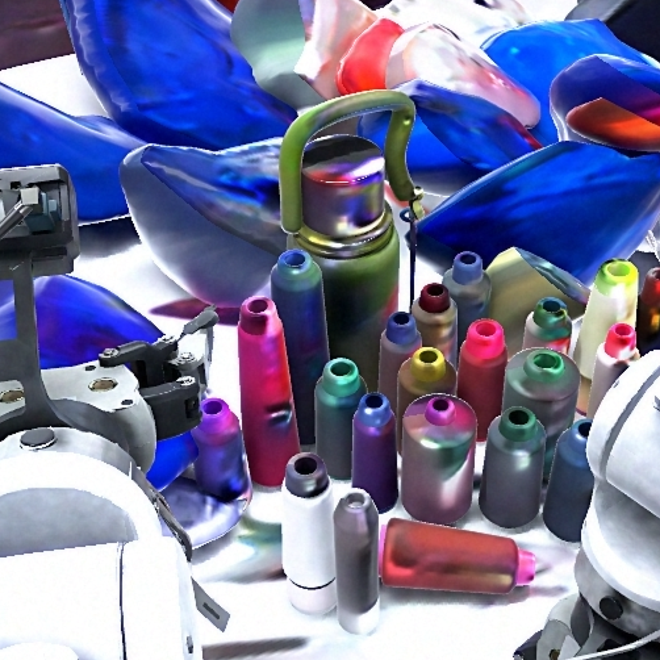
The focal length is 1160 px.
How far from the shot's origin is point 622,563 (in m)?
0.583

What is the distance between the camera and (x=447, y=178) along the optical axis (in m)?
1.021

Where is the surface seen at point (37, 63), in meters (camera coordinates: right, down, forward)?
(-0.368, -0.335, 1.461)

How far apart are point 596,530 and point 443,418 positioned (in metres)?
0.253

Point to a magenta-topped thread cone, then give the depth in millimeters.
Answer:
(450, 422), 845 millimeters

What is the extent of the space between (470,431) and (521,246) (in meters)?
0.209

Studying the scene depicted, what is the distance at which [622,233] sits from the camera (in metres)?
1.007

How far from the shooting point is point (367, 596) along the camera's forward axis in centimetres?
80.4

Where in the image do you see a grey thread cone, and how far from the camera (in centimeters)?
[502, 501], 87.5 centimeters

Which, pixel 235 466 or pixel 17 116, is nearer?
pixel 235 466

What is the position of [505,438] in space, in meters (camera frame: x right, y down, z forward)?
(0.128, 0.079, 0.844)

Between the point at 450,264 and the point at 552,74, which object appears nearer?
the point at 450,264

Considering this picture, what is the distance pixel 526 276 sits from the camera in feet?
3.149

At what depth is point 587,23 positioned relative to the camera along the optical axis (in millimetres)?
1328

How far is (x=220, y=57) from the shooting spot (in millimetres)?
1251

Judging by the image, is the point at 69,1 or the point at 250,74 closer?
the point at 250,74

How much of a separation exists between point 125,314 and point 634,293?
40.4cm

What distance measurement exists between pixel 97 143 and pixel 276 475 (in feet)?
1.405

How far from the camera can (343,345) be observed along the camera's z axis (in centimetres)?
94.5
